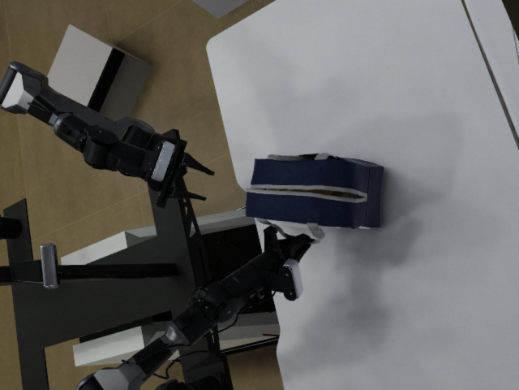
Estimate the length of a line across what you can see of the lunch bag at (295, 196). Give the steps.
Physical size: about 26.9 cm
Endpoints: (246, 194), (381, 202)
Size in the image = sqrt((381 - 246)^2 + (202 - 194)^2) = 135 px
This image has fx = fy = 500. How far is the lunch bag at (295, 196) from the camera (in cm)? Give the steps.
Distance = focal length * physical size / size in the image = 500 * 26.9 / 135 = 99.6 cm
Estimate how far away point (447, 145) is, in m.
0.98
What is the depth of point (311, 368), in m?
1.07
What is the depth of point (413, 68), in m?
1.03
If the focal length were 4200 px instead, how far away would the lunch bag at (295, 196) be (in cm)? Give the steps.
Distance = focal length * physical size / size in the image = 4200 * 26.9 / 135 = 836.9 cm
